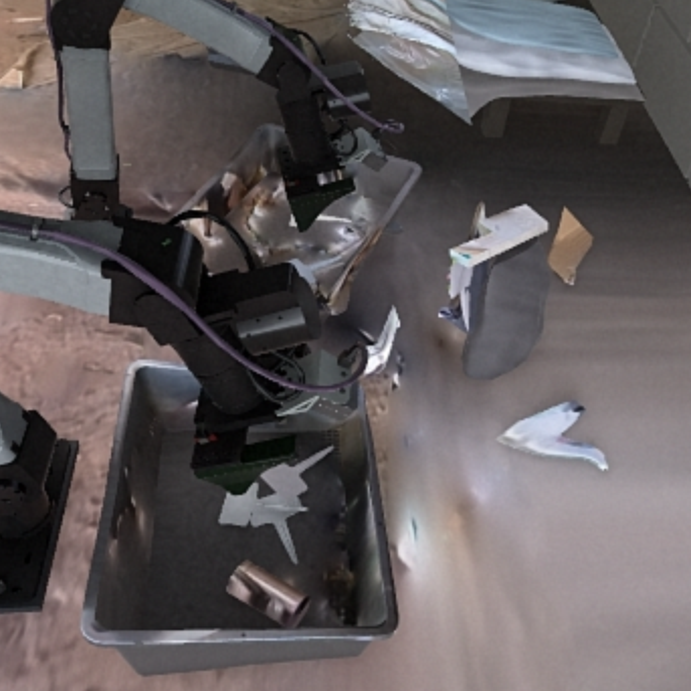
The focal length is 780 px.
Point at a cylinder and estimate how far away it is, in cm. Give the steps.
Position in the image: (289, 605)
Edges: (234, 574), (304, 616)
Size in pixels = √((304 − 234)² + (616 − 574)²) = 82 px
Physical size ≈ 8.8 cm
Depth = focal length × physical size / size in pixels = 780 × 8.8 / 82 = 83.7 cm
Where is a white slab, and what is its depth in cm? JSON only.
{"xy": [498, 241], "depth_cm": 104.7}
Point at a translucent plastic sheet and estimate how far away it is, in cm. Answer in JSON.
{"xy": [427, 59], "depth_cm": 142.9}
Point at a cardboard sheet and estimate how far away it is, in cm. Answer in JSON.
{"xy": [568, 245], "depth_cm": 139.5}
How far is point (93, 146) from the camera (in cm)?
103.5
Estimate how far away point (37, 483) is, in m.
0.770
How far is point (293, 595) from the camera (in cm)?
82.4
